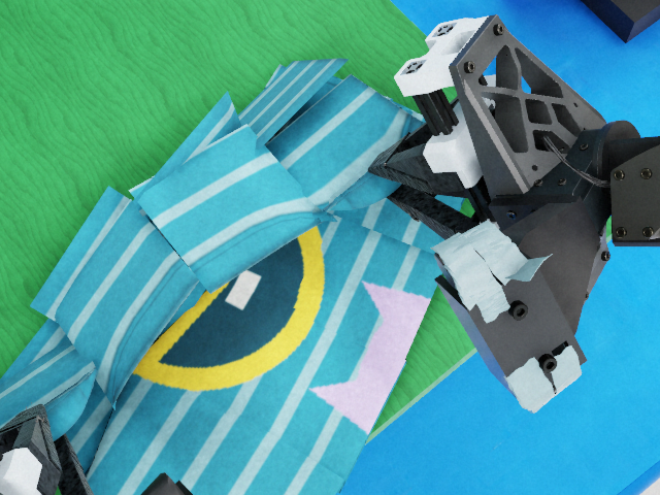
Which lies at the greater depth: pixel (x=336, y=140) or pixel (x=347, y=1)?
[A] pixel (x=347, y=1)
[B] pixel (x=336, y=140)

A

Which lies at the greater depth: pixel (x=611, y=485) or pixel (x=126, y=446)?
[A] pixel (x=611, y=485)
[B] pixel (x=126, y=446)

A

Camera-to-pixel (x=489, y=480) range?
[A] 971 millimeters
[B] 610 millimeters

B

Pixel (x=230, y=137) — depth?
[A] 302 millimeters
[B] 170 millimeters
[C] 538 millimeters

C

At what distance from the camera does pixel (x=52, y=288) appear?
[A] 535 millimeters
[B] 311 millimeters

A

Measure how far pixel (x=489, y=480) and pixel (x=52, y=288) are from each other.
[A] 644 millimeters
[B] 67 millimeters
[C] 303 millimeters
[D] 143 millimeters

C

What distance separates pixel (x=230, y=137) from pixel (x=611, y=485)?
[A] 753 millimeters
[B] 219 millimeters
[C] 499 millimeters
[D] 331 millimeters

D

